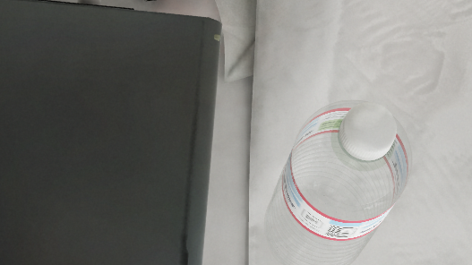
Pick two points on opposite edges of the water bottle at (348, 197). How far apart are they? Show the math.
Real size: about 6.0 cm
Endpoints: (286, 161), (384, 218)
Size in the image = sqrt((384 - 286)^2 + (218 - 161)^2) = 113 px
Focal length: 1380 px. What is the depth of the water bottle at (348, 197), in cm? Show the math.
Distance = focal length * real size / size in the image = 1380 * 6.0 / 113 = 73.3 cm
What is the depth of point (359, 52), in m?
0.884
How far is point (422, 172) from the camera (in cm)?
87.5
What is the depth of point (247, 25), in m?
0.906
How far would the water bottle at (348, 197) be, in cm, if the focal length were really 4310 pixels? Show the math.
Distance = focal length * real size / size in the image = 4310 * 6.0 / 113 = 228.8 cm
